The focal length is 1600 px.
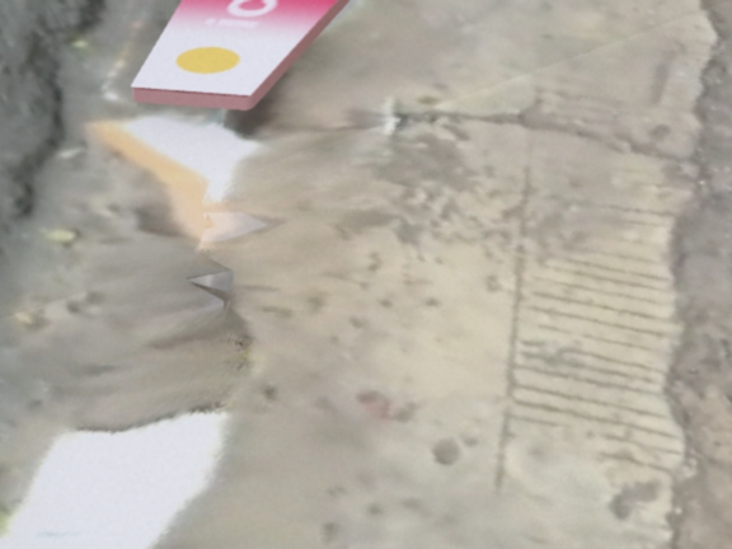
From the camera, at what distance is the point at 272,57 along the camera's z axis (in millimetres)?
1107

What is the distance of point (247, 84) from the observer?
1.10m

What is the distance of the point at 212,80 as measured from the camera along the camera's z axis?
3.631 ft

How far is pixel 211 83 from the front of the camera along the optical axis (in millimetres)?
1105

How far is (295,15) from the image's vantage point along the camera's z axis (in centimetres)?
112.5

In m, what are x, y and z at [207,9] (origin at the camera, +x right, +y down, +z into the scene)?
(-0.114, -0.191, 1.157)

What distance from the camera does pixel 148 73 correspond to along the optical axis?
1123 mm

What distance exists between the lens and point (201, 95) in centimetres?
110.4

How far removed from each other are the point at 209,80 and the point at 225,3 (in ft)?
0.27

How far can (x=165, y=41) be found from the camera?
3.746 ft

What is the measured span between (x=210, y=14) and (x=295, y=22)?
0.07 meters

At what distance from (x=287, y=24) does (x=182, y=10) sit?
88 millimetres

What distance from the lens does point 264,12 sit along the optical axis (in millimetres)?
1138

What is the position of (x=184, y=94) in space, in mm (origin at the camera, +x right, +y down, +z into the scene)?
(-125, -124, 1107)

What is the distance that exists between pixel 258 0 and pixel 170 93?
0.10m

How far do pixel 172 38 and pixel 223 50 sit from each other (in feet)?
0.14

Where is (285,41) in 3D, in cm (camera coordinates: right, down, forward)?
(-5.6, -16.2, 111.3)

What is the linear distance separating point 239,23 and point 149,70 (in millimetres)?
73
